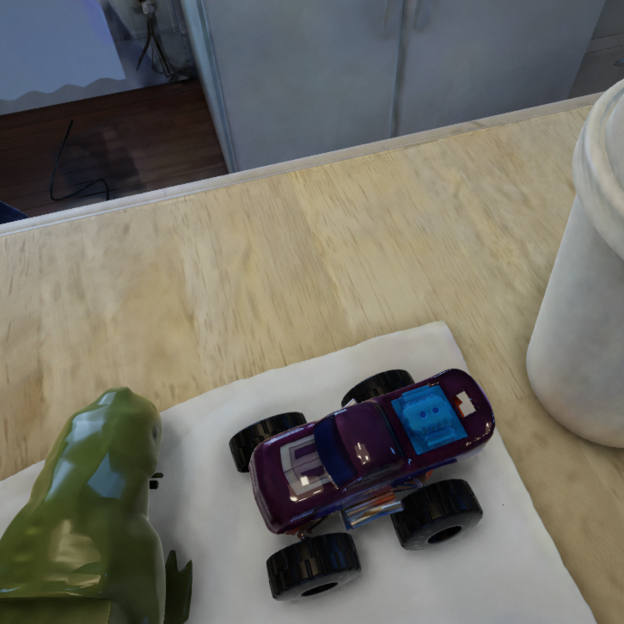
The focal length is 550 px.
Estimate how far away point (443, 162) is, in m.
0.294
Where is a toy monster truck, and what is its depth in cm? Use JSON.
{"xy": [291, 468], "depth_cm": 15.3}
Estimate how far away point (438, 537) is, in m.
0.174
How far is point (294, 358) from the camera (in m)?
0.226
